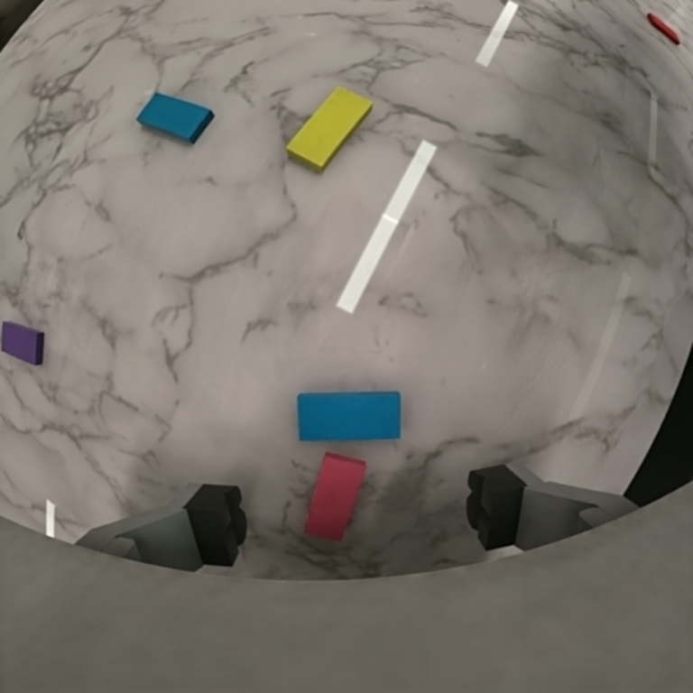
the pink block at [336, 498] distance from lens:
142 mm.
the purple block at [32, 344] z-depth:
135 mm.
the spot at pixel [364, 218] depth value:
139 mm.
